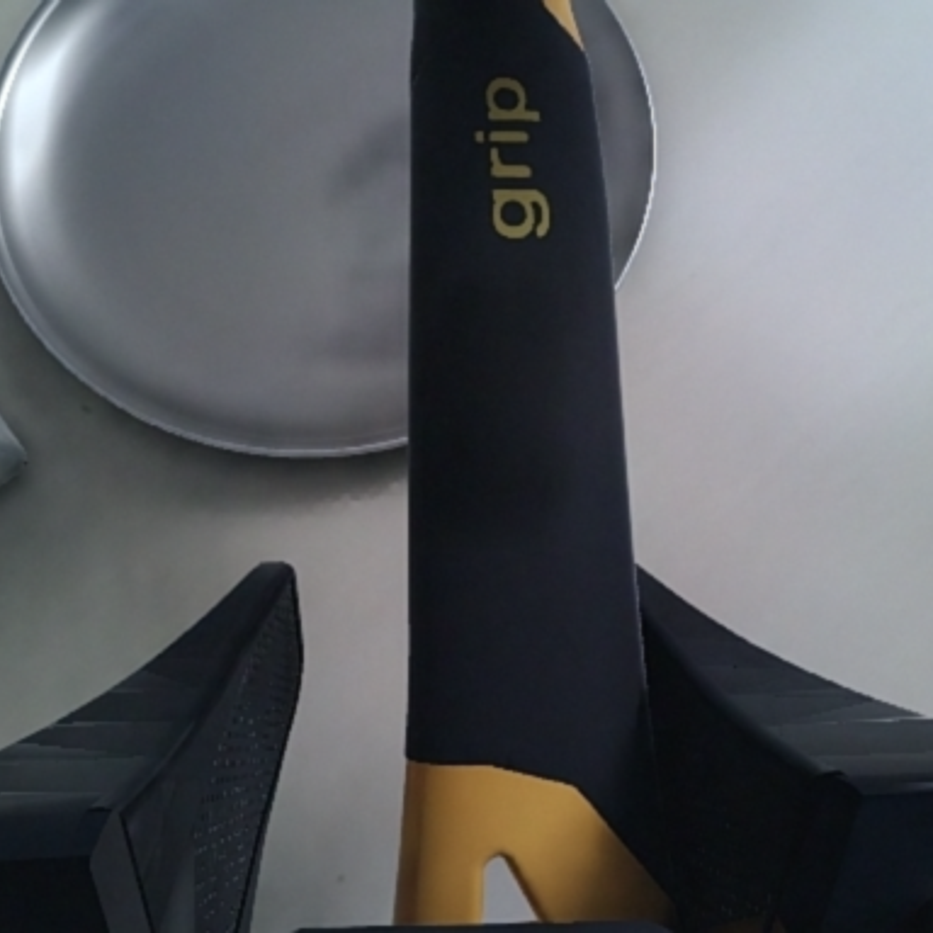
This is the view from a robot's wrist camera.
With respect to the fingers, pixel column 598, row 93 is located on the right.
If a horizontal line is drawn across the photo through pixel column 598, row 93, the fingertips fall below it.
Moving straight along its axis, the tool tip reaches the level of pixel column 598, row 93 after 14 centimeters.
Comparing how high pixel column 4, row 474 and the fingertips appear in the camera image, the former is higher.
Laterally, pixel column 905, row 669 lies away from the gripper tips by 13 centimeters to the right.
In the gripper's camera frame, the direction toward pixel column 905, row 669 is down.
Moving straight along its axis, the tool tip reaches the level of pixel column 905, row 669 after 4 centimeters.
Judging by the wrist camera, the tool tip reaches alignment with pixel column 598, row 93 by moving up.
